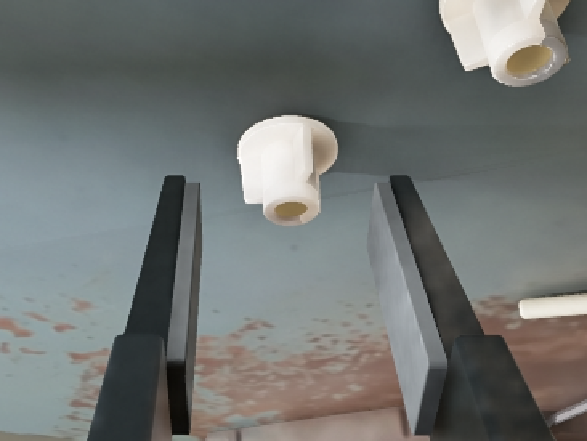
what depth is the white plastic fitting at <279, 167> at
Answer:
It's 15.7 centimeters away.
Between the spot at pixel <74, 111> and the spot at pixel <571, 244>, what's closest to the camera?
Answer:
The spot at pixel <74, 111> is nearer the lens.
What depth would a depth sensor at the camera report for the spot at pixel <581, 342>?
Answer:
28.0 centimeters from the camera.
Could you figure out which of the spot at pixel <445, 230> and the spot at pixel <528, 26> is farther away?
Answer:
Probably the spot at pixel <445, 230>.
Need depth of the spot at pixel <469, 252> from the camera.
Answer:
Around 21.6 centimeters.
